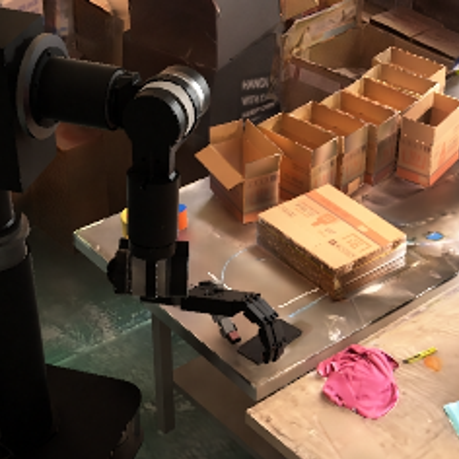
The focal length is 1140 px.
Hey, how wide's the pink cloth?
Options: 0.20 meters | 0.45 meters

0.20 meters

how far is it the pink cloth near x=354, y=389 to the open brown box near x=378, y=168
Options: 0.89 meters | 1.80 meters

0.89 meters

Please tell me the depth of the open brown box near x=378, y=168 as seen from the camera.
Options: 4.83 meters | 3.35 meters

3.35 meters

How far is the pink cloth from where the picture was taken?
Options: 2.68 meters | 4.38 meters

2.68 meters

